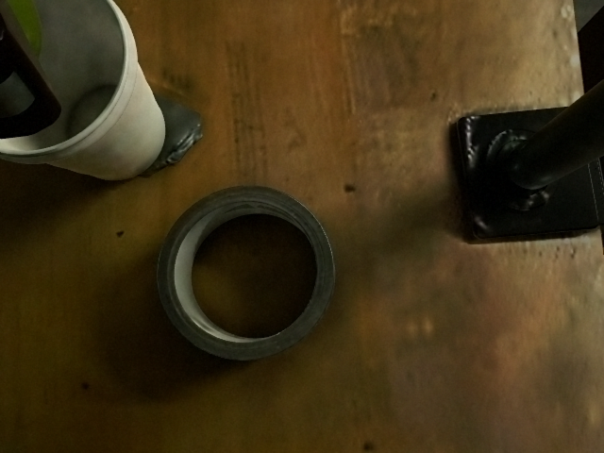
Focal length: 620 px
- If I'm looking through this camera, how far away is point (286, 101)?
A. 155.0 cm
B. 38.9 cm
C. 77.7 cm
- B
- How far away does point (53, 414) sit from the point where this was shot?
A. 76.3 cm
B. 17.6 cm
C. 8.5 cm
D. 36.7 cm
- D
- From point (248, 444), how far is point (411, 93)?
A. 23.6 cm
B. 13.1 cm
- A
